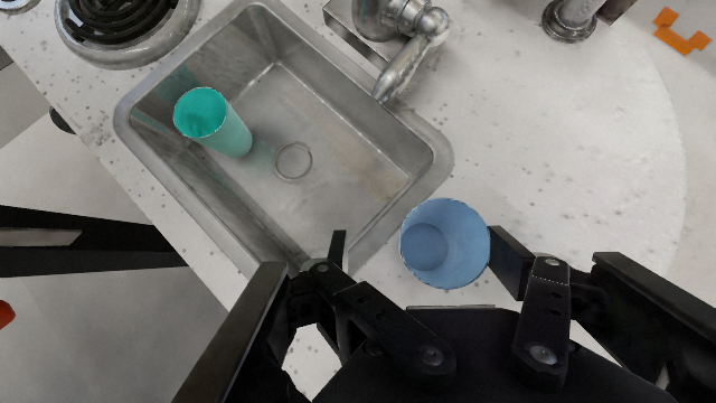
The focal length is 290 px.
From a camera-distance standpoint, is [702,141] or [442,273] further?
[702,141]

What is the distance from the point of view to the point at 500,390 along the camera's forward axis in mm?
66

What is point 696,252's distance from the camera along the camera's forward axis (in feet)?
2.388

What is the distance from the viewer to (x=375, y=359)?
0.075m

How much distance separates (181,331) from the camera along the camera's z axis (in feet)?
2.481

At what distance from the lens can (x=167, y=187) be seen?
23.7cm

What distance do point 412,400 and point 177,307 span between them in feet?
2.926

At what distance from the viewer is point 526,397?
0.064 m

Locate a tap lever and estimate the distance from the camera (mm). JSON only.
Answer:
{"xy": [424, 24], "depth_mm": 197}

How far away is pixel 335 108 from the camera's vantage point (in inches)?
12.31

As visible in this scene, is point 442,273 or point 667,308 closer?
point 667,308

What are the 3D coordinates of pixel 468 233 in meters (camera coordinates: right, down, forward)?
(0.067, 0.019, 0.175)

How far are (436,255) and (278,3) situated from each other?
263 mm

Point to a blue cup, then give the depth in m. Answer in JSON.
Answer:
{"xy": [451, 262], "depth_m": 0.197}

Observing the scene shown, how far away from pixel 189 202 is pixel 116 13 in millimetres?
181

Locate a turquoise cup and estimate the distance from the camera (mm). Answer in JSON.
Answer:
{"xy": [212, 115], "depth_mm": 289}

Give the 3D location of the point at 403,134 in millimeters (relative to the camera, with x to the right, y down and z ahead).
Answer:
(39, -57, 248)

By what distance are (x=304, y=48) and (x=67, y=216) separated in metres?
0.448

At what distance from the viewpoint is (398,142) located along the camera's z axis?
0.264 metres

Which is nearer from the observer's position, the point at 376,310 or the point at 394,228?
the point at 376,310
